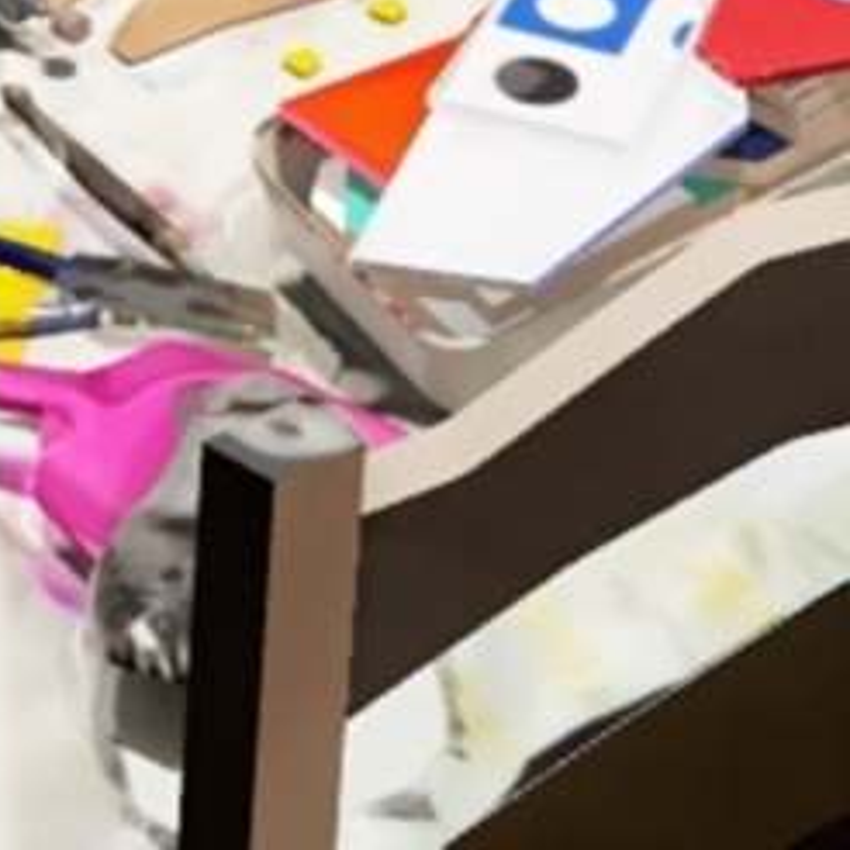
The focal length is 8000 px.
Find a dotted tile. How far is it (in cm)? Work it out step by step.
Location: (609, 81)
Opposite edges: (474, 29), (670, 78)
Apparent span = sqrt((670 - 474)^2 + (78 - 29)^2) = 202 px
True span: about 7.6 cm
Distance from the camera = focal length * true span / apparent span = 8000 * 7.6 / 202 = 301.0 cm
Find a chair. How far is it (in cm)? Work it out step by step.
Location: (274, 623)
Opposite edges: (186, 712), (820, 190)
Apparent span = sqrt((820 - 186)^2 + (712 - 190)^2) = 821 px
True span: about 25.8 cm
Distance from the camera = focal length * true span / apparent span = 8000 * 25.8 / 821 = 251.4 cm
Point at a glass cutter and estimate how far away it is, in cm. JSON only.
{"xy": [108, 198], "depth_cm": 295.4}
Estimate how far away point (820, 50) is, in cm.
290.0
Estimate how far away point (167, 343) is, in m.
2.862
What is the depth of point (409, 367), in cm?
284.7
